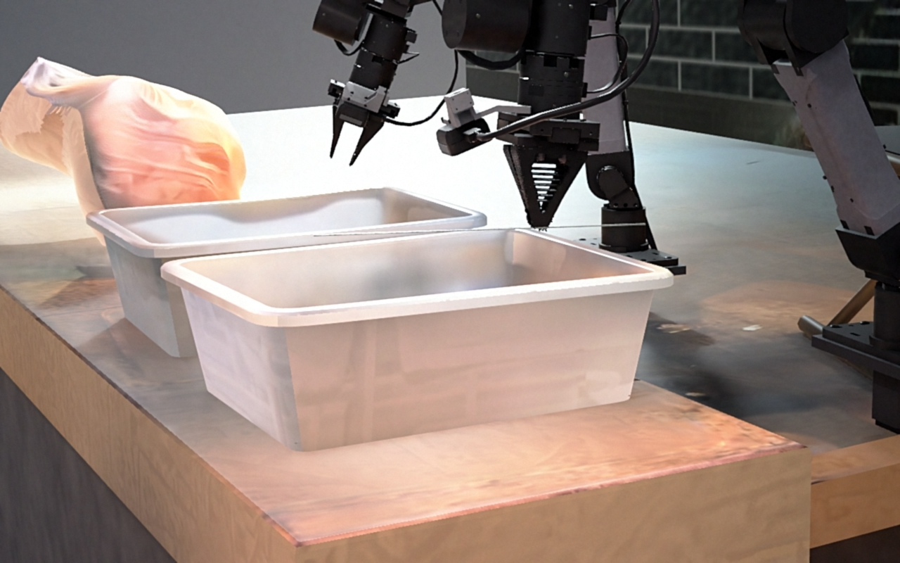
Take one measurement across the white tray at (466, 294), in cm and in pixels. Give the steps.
Actual span ≈ 42.9 cm
Edges: (199, 359), (648, 314)
Span in the image = √((648 - 199)² + (359 - 314)²) = 451 px
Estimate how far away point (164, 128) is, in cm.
232.8
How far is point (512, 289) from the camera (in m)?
1.337
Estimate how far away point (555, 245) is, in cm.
159.0
